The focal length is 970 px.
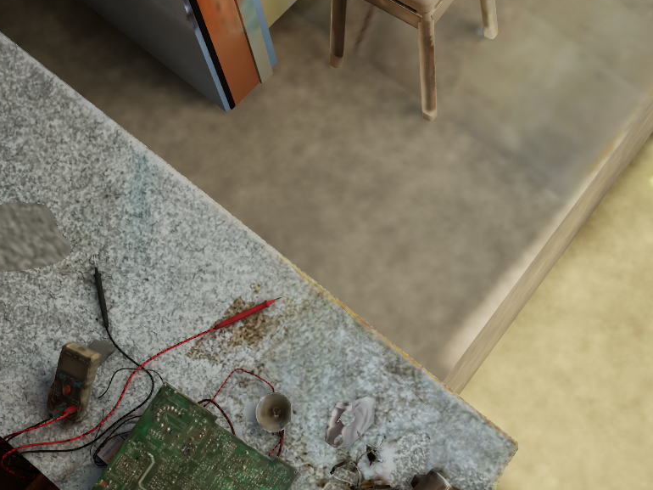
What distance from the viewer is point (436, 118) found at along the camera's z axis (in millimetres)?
2506

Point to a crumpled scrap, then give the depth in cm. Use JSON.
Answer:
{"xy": [359, 426], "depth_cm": 146.3}

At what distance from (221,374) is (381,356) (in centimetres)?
25.0

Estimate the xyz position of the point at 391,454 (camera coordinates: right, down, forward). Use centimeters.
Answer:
(9.7, 31.3, 144.7)

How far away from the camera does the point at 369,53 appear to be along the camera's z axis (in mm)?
2598

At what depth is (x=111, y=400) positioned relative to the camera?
1521 mm

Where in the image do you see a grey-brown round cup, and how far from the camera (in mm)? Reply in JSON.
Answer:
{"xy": [270, 408], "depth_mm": 1474}

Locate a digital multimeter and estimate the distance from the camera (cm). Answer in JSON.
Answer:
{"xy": [72, 380], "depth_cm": 148.1}

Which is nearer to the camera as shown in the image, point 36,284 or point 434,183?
point 36,284

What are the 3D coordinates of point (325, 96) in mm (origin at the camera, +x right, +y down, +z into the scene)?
(-3, -393, 2563)

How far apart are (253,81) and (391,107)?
1.219ft

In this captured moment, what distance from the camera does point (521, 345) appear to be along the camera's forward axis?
270.8 centimetres

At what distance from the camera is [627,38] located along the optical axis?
8.325 feet

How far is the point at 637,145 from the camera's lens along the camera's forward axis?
109.44 inches

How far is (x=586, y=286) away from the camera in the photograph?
108.32 inches

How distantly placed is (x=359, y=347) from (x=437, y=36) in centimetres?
132.8

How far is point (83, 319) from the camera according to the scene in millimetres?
1575

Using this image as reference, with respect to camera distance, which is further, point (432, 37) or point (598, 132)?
point (598, 132)

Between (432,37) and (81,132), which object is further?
(432,37)

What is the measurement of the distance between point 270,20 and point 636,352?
136.6 cm
